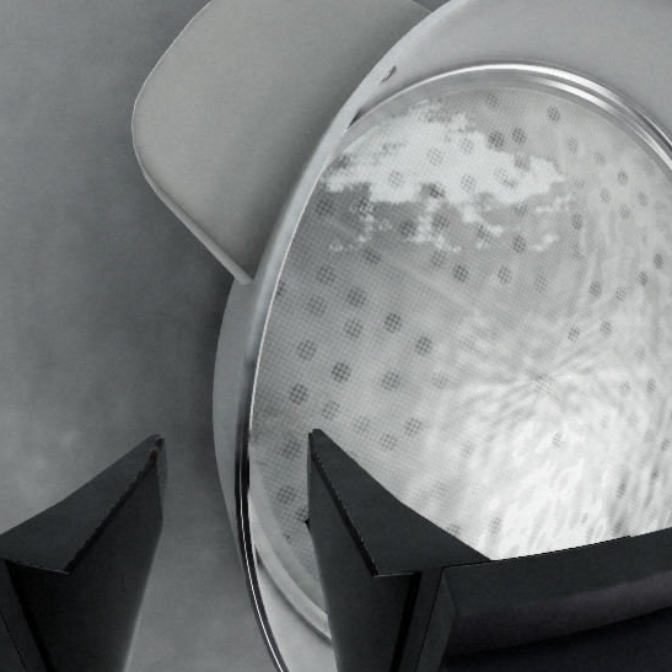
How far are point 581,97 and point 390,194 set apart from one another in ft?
0.310

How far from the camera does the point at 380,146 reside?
0.182m

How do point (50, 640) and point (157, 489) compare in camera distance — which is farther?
point (157, 489)

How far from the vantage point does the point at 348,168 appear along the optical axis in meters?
0.179

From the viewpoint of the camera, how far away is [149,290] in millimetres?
170

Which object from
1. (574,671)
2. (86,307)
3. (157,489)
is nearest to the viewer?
(574,671)

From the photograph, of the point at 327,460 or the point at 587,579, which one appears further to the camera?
the point at 327,460

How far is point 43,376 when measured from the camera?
0.532ft

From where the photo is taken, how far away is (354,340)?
0.598 ft

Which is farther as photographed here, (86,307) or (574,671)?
(86,307)

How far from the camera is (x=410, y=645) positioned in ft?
0.194

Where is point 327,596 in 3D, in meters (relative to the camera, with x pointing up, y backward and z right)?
(-0.049, -0.100, 0.000)

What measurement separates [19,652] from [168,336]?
0.417ft

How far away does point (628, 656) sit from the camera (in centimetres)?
4.6

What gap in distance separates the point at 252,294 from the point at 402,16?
7.3cm

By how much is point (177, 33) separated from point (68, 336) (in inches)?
4.25

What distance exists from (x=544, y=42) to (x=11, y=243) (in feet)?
0.623

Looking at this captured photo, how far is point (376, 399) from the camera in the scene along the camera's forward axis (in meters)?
0.185

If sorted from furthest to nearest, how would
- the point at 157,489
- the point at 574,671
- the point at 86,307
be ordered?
the point at 86,307
the point at 157,489
the point at 574,671

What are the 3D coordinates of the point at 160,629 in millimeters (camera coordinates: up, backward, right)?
(-104, -176, -57)

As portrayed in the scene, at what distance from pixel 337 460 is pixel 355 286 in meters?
0.084

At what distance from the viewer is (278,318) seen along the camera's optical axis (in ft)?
0.575

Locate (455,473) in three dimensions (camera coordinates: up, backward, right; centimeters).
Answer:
(-4.8, -19.5, 4.2)
